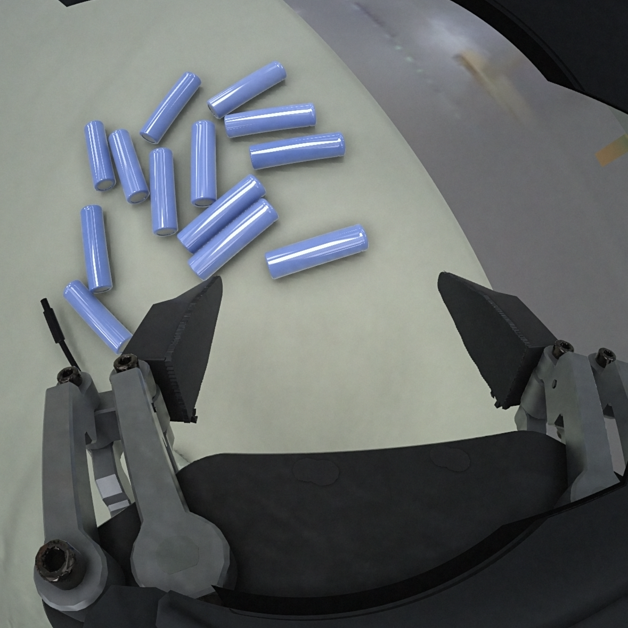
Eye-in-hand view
TCP to the surface at 238,133 along tool axis ... 0.141m.
TCP to the blue battery @ 305,257 along tool axis ... 0.080m.
TCP to the surface at 175,112 along tool axis ... 0.157m.
TCP to the surface at 264,86 along tool axis ... 0.164m.
the blue battery @ 305,257 lateral displacement from the gripper axis ... 0.006m to the left.
the surface at 264,86 side relative to gripper (left/right) ... Left.
